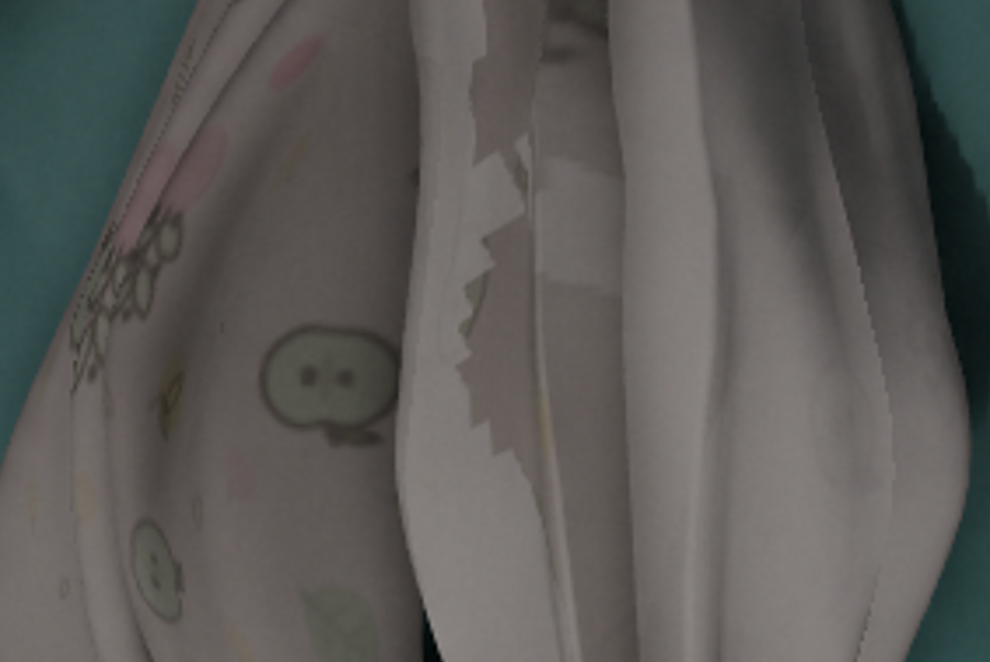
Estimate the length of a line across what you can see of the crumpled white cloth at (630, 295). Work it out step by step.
Physical size ~ 13.6 cm
Opposite edges: (73, 295), (944, 295)
Apparent size = 944 - 73 = 871 px
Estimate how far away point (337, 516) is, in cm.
20.1
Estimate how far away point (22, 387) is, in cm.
24.3
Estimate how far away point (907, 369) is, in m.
0.18
